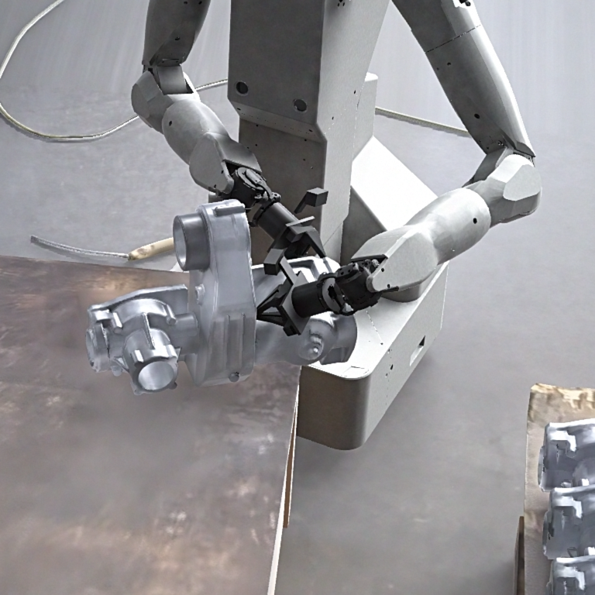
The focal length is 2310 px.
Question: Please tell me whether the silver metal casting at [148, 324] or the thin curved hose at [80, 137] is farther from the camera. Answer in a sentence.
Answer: Comparing the thin curved hose at [80, 137] and the silver metal casting at [148, 324], the more distant object is the thin curved hose.

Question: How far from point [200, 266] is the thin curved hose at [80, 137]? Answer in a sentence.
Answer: From the thin curved hose at [80, 137] to point [200, 266] it is 1.67 m.

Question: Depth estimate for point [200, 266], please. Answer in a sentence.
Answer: The depth of point [200, 266] is 3.97 m.

